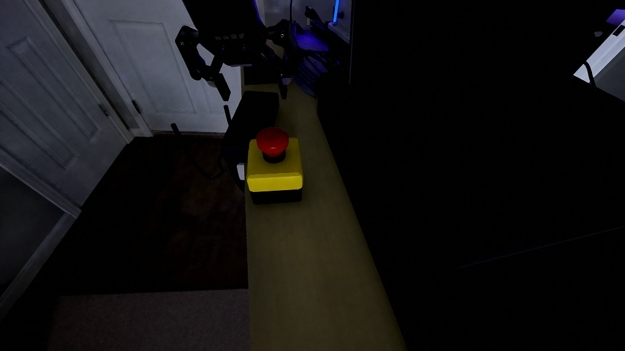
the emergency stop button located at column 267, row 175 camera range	10.9 inches
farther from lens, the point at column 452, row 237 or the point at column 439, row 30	The point at column 439, row 30
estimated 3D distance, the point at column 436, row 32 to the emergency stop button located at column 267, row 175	11.6 inches
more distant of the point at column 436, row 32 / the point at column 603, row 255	The point at column 436, row 32
